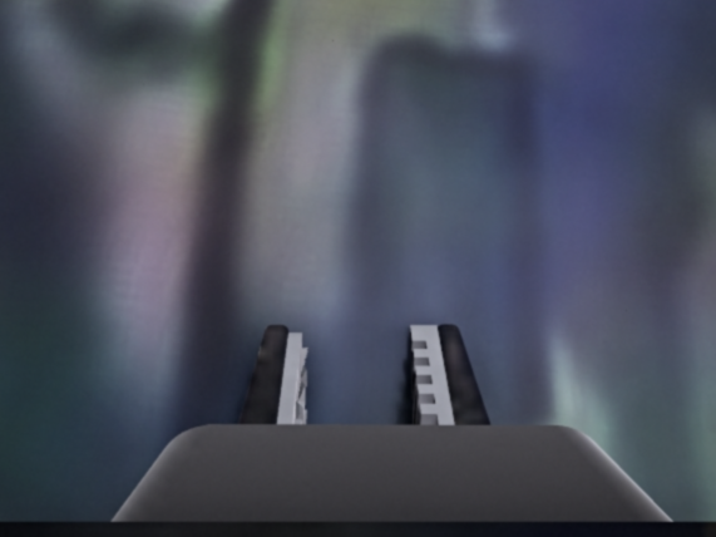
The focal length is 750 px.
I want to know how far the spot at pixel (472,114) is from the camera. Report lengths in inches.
5.1
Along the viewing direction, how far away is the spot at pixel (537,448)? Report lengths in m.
0.036
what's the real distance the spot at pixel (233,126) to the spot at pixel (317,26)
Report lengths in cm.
2.4
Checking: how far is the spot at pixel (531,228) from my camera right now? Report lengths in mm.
121
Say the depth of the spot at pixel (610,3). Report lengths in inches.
5.4
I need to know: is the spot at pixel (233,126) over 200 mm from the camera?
No.
